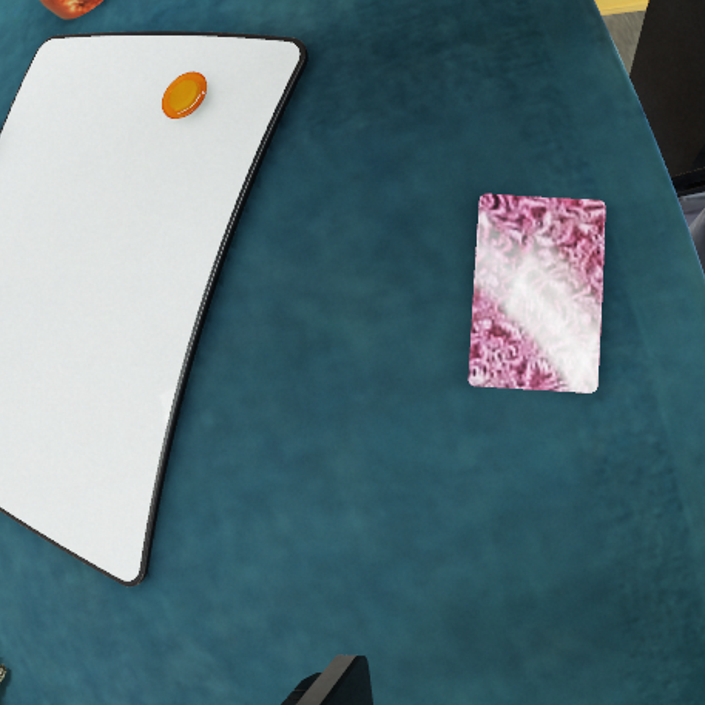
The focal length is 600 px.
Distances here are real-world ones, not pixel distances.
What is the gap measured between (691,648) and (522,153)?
24.2 centimetres

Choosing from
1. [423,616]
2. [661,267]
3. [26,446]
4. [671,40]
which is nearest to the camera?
[661,267]

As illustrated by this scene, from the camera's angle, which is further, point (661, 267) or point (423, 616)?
point (423, 616)

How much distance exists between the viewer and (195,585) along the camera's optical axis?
29.4cm

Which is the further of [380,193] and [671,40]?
[671,40]

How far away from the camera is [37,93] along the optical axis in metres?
0.36

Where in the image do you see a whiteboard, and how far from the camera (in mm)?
(84,250), 326 mm

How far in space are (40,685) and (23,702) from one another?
0.03 metres

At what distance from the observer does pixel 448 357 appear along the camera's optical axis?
0.26 meters

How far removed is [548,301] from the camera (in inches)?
9.80

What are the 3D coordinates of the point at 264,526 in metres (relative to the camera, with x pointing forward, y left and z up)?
(0.283, 0.045, -0.082)

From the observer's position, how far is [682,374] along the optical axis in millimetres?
229

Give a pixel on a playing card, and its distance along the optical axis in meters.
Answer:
[551, 238], 0.251 meters

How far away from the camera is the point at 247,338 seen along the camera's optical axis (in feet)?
0.96

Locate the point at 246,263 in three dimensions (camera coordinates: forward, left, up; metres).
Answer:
(0.296, 0.054, 0.045)

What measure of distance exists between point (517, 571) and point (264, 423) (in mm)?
137

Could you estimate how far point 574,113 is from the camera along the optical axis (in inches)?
9.96

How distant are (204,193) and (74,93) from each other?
0.476 ft

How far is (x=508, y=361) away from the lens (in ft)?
0.83
